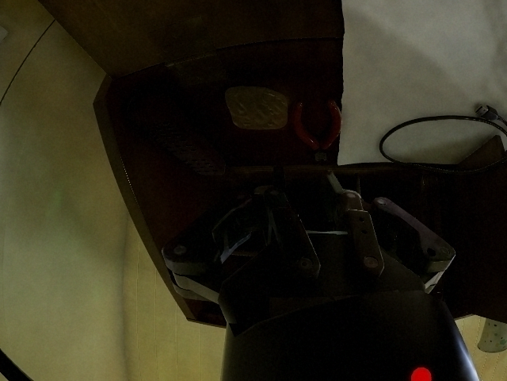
Prompt: whats the distance to the pliers at [330, 101] from the gripper fingers
Give it in millimeters. Don't use digits.
Response: seventy-two millimetres

Prompt: How far is the clear wrapper at [254, 100] displaced sideways from the gripper fingers? Give it in millimeters. Don't use digits.
Response: thirty-nine millimetres to the left

Prompt: How far is the clear wrapper at [254, 100] beyond where the jaws currently end, along the gripper axis? Give it in millimeters. Don't use digits.
Response: forty-five millimetres

Prompt: State the lateral offset of pixel [436, 152] with respect to the gripper tips. Give it in millimeters. Don't use digits.
Response: two hundred six millimetres to the right

